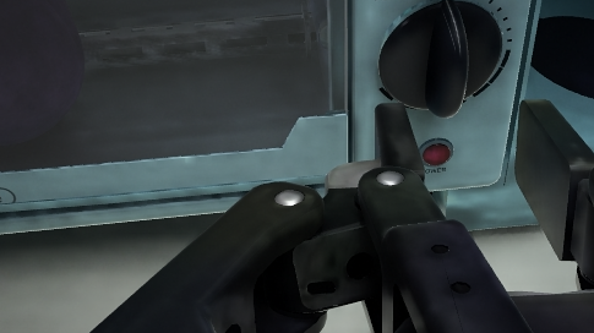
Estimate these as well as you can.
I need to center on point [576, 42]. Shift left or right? For point [576, 42], it's right.
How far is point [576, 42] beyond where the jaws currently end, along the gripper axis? About 134 millimetres along the axis.
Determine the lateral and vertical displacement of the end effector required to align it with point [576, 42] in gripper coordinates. You'd move 75 millimetres to the right and 16 millimetres down.
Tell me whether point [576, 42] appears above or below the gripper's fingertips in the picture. Point [576, 42] appears above the gripper's fingertips in the picture.
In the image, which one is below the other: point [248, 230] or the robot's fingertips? In the image, point [248, 230] is below the robot's fingertips.
